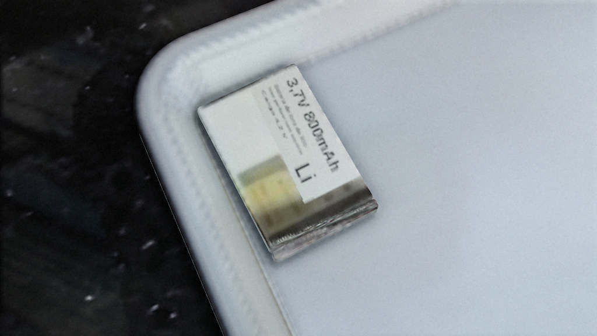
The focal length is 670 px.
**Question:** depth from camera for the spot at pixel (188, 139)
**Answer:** Approximately 20 cm.

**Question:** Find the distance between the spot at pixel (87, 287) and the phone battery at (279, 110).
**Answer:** Roughly 8 cm in a straight line.

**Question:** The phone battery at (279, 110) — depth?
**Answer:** Roughly 20 cm.

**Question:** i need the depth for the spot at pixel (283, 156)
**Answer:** Close to 20 cm.

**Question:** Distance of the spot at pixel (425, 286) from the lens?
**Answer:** About 19 cm from the camera.

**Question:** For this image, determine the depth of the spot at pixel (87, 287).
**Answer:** The spot at pixel (87, 287) sits about 19 cm away.

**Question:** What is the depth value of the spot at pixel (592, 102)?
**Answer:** 21 cm, roughly.

